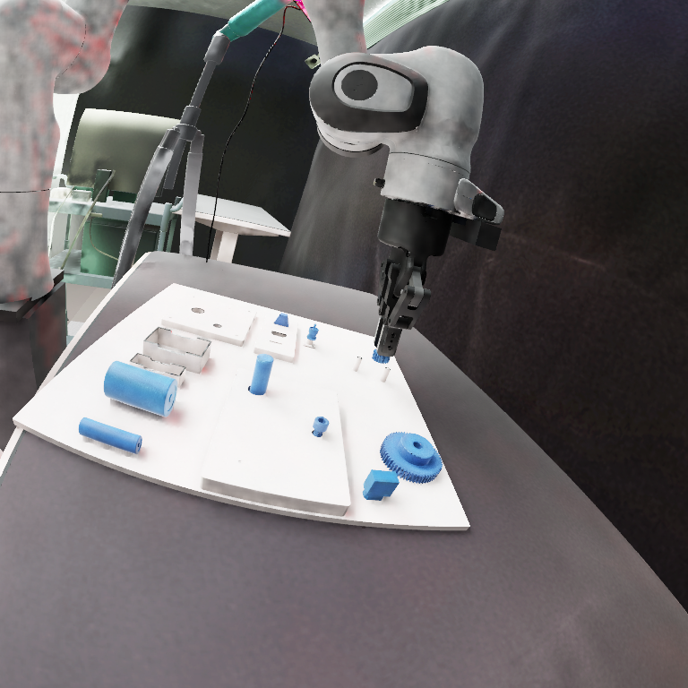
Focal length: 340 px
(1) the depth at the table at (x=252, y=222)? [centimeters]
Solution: That's 149.2 cm.
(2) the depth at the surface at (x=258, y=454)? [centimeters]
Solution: That's 23.4 cm.
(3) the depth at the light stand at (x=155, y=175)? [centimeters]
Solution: That's 50.3 cm.
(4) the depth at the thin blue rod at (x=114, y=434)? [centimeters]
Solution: That's 19.3 cm.
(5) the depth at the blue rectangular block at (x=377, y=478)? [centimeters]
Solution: That's 23.4 cm.
